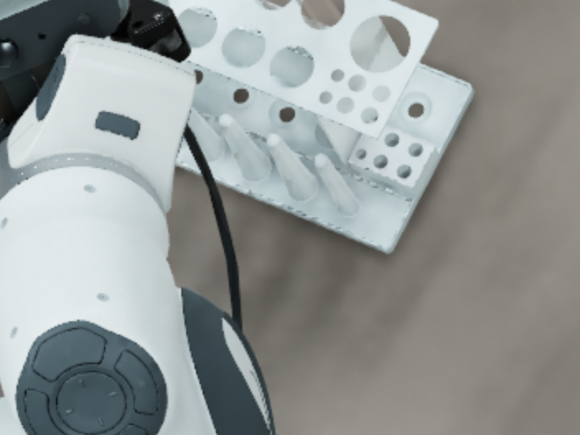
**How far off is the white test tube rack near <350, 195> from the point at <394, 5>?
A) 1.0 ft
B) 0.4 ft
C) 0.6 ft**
B

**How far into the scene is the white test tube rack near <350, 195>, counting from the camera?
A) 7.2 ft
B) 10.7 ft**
B

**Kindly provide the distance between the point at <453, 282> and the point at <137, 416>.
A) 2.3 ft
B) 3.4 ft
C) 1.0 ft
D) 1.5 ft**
D

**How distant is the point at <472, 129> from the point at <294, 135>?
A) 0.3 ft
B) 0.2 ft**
A

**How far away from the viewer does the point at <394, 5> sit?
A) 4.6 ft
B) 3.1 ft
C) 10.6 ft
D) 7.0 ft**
C

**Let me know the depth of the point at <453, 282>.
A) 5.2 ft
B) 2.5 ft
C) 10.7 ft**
C

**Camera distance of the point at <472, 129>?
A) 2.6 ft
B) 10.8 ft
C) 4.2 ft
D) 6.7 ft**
B

